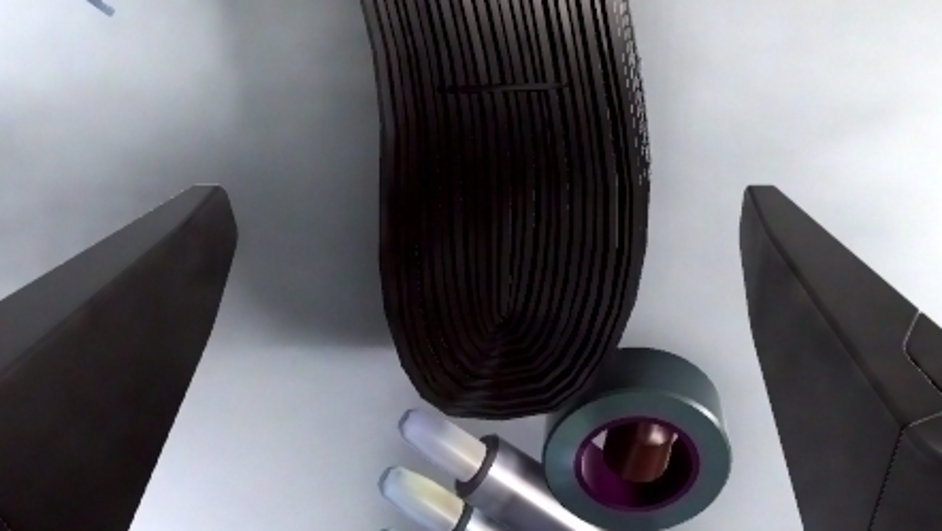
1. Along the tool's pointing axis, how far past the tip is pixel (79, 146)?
Close to 5.1 centimetres.
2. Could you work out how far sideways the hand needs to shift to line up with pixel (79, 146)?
It comes to 9.4 centimetres left.
